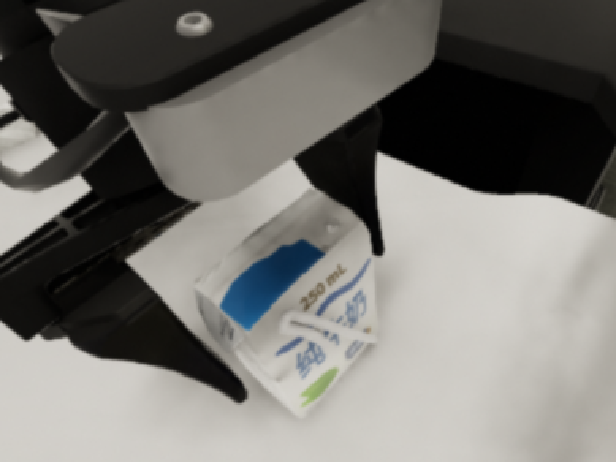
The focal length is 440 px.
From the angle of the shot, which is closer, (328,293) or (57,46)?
(57,46)

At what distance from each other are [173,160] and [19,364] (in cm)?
26.3

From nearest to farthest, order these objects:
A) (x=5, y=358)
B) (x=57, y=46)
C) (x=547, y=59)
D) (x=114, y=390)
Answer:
(x=57, y=46) < (x=114, y=390) < (x=5, y=358) < (x=547, y=59)

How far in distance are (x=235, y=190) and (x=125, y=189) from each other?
0.178 feet

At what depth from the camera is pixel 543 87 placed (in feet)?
1.22

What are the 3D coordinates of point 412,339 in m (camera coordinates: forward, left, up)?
(0.248, -0.061, -0.062)

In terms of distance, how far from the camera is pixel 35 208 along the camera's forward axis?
1.185 ft

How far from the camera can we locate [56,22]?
0.303ft

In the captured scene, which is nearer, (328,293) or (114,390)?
(328,293)

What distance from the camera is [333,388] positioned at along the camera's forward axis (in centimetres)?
24.0

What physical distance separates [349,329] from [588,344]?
140 millimetres

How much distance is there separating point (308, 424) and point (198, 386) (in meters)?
0.07

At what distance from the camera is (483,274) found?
264 mm

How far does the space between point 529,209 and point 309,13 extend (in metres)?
0.26

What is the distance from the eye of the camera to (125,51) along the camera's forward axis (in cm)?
7.1

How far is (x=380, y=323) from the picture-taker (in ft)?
0.84

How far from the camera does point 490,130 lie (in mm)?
586

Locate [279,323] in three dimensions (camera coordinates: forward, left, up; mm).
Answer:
(160, 9, -33)

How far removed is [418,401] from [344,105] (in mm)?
185

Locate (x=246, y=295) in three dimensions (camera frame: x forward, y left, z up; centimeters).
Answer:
(16.1, 2.0, -2.2)

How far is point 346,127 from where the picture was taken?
0.529 ft

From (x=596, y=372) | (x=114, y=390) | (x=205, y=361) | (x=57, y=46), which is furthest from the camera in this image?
(x=114, y=390)

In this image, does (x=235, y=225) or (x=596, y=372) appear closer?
(x=596, y=372)
